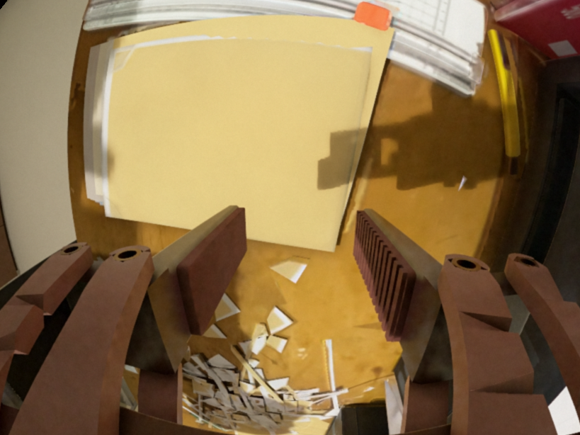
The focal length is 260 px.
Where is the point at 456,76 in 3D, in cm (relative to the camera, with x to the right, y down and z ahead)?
(12.1, -10.9, 14.7)

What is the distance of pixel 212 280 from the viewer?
0.07 m

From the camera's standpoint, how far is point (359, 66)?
0.15 metres

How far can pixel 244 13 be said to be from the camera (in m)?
0.15

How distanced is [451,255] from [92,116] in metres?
0.28

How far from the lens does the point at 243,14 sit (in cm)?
15.0

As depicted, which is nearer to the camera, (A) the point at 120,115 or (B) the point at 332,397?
(A) the point at 120,115

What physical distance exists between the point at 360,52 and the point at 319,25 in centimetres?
3.3

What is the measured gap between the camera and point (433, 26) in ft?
0.45

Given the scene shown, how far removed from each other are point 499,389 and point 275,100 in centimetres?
18.2

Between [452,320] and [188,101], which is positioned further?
[188,101]

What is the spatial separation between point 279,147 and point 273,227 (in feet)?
0.19

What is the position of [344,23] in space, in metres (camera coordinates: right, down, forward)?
(0.034, -0.131, 0.139)

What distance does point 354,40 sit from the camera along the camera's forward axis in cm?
14.4

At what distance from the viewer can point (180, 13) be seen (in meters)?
0.15

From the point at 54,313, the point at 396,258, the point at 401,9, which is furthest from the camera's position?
the point at 54,313

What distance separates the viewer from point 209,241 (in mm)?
68
